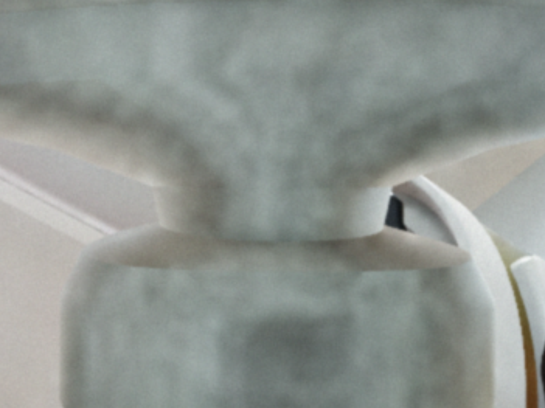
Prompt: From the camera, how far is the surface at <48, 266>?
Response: about 708 millimetres

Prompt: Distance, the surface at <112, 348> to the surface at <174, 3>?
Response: about 26 millimetres

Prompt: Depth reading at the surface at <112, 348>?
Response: about 78 millimetres

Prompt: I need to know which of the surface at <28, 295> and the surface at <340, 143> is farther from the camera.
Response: the surface at <28, 295>

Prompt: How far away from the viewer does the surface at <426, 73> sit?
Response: about 75 millimetres

